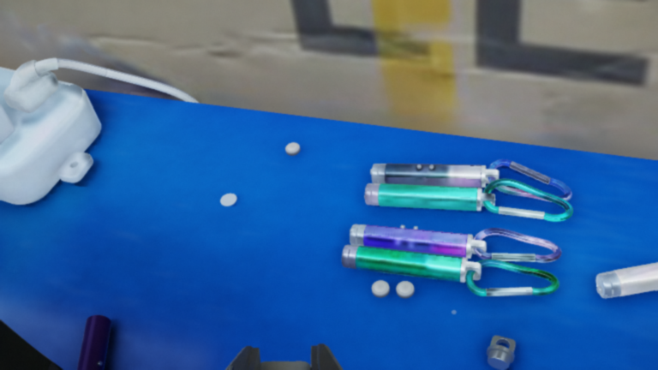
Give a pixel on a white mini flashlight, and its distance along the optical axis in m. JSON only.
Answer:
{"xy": [621, 283], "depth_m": 0.352}

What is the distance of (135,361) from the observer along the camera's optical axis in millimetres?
376

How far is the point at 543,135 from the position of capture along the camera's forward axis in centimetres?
44.9

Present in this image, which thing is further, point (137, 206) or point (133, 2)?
point (133, 2)

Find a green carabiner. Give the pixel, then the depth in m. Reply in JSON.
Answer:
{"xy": [493, 208], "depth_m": 0.403}

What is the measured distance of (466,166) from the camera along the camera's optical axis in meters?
0.42

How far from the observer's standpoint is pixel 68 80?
565mm

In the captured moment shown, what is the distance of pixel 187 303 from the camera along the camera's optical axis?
15.61 inches

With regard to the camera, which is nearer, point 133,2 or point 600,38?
point 600,38

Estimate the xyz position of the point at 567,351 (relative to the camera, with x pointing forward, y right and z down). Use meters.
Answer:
(0.345, 0.111, 0.078)

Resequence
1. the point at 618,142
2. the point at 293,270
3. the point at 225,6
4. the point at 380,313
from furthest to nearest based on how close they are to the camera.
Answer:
1. the point at 225,6
2. the point at 618,142
3. the point at 293,270
4. the point at 380,313

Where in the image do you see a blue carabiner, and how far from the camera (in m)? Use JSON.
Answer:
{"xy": [517, 165], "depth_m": 0.419}

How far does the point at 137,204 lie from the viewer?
0.45 meters

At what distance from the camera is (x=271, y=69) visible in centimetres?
49.0

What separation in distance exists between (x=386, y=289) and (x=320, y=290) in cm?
3.5

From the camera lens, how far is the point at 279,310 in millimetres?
385

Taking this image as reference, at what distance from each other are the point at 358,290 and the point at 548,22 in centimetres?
17.3

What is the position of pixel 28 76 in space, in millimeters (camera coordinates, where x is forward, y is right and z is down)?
(467, -189, -68)

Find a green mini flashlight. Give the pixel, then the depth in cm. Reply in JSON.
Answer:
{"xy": [402, 265], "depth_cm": 37.9}

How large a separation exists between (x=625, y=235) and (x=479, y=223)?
75mm

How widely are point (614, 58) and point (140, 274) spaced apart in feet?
0.93
